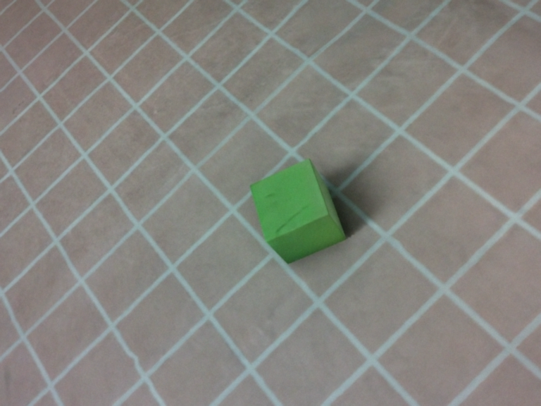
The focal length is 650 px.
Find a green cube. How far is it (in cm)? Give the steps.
Position in the image: (282, 199)
Edges: (278, 171), (313, 253)
Apparent size = √((313 − 278)² + (253 − 171)²) = 89 px
Physical size ≈ 4.6 cm
Depth = focal length × physical size ÷ apparent size = 650 × 4.6 ÷ 89 = 33.6 cm
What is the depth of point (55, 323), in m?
0.381
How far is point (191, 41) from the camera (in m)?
0.440
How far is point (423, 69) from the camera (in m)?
0.359
